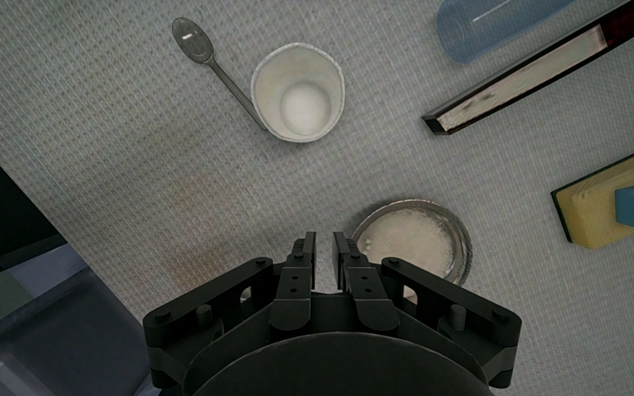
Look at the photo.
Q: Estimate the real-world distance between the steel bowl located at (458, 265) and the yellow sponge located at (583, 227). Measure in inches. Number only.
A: 5.5
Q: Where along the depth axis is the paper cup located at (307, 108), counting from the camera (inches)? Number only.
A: 11.4
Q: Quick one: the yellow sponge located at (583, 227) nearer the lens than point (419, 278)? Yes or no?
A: No
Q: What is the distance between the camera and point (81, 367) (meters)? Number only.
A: 0.409
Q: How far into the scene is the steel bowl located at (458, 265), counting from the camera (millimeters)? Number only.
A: 298
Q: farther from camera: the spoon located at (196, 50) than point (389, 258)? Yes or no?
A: Yes
